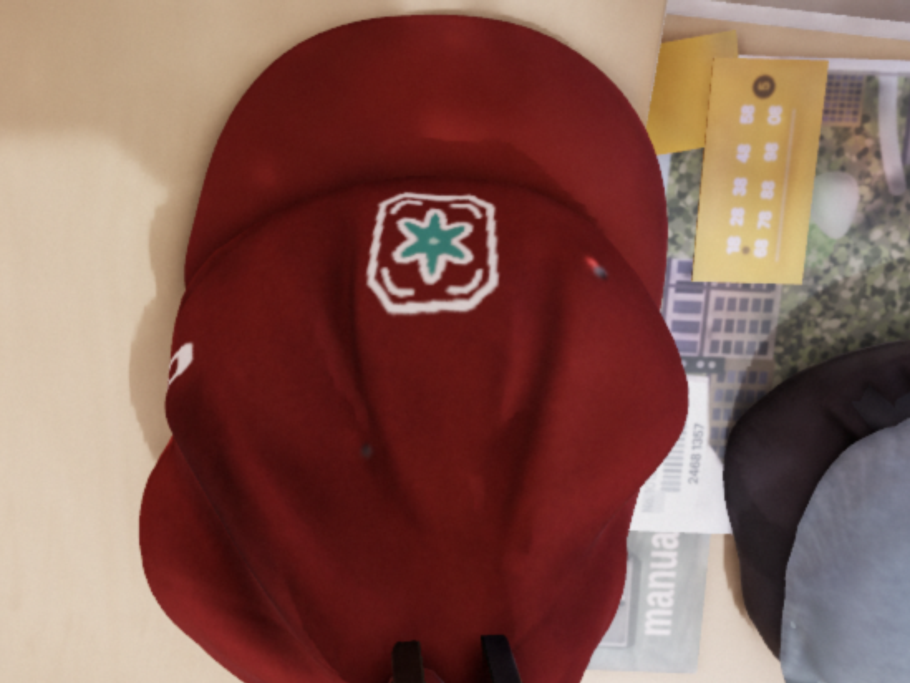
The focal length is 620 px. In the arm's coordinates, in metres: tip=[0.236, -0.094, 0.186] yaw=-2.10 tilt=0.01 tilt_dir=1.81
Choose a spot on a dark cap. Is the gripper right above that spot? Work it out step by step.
Dark cap: pixel (831, 420)
Going straight down, the gripper lands at: (417, 495)
Offset right in the picture: about 0.179 m
Offset up in the picture: about 0.034 m
Picture right, in the arm's axes = (cos(yaw), sin(yaw)) = (cos(-2.10), sin(-2.10)) = (-0.505, -0.863)
Picture up, in the arm's axes = (-sin(yaw), cos(yaw)) = (0.863, -0.505)
Move = offset right * picture right + offset up * picture up = 0.179 * (-0.505, -0.863) + 0.034 * (0.863, -0.505) = (-0.061, -0.172) m
Goal = tip + move = (0.236, -0.094) + (-0.061, -0.172) = (0.175, -0.266) m
Distance to move = sqrt((-0.061)^2 + (-0.172)^2) = 0.182 m
Lined up (within 0.02 m)? 0.182 >= 0.02, so no
